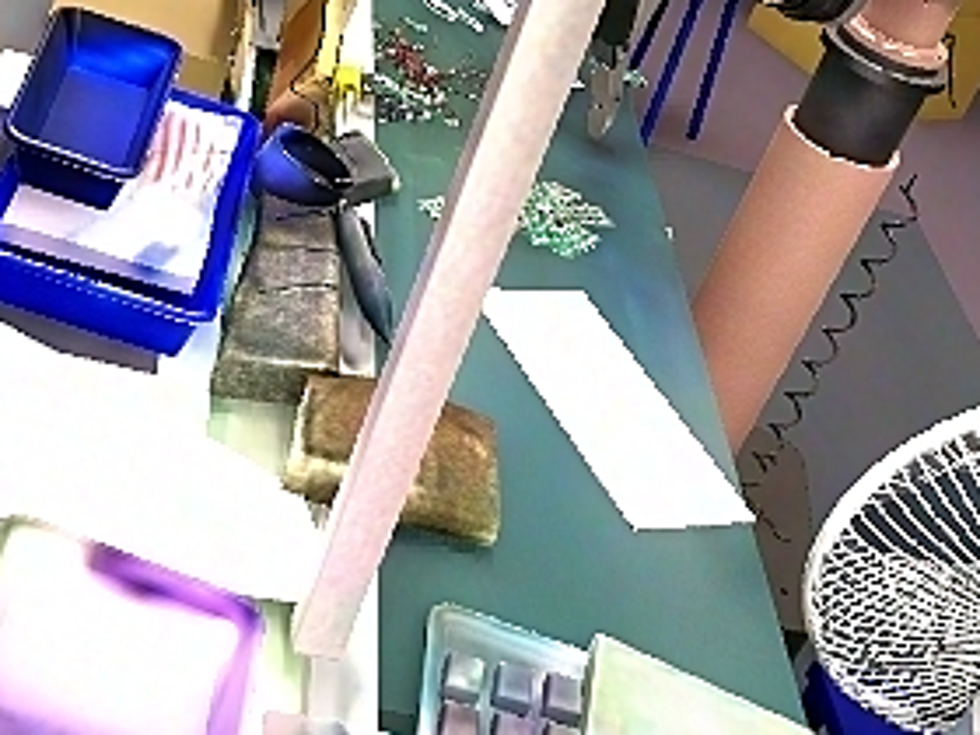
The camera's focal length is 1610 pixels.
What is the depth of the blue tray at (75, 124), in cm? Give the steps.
Real size ~ 13.3 cm
Edges: (21, 83), (157, 132)
Size in pixels = sqrt((157 - 21)**2 + (132 - 83)**2) = 145 px
Depth = focal length * real size / size in pixels = 1610 * 13.3 / 145 = 147.7 cm
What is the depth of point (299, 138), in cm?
171.0
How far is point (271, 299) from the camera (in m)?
1.513
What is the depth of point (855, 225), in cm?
206.3
